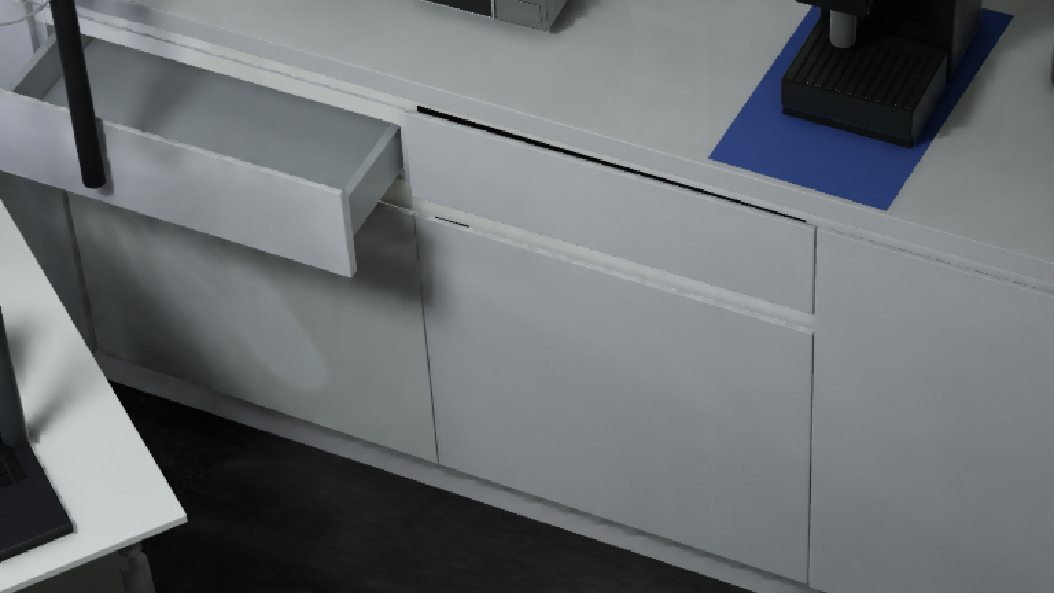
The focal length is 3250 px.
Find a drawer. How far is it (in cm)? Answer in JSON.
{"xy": [700, 223], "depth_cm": 427.7}
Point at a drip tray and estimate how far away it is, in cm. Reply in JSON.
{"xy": [876, 102], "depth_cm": 416.1}
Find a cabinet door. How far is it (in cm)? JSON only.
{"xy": [719, 464], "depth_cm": 460.2}
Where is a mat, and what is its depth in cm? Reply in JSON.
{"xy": [774, 139], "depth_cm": 422.0}
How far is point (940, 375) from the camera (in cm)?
426.7
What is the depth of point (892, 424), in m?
4.375
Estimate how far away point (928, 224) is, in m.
4.097
